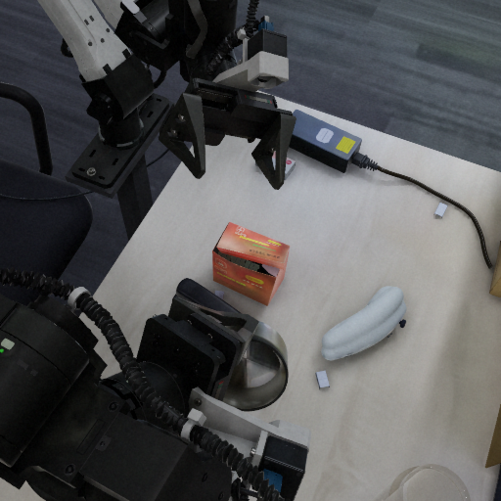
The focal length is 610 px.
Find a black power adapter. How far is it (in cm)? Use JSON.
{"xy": [319, 145], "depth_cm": 96.0}
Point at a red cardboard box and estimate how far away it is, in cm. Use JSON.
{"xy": [250, 249], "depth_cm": 79.6}
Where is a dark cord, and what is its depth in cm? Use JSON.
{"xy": [485, 258], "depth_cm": 89.3}
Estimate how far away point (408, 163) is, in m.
0.99
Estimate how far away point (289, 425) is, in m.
0.43
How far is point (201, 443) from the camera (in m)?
0.32
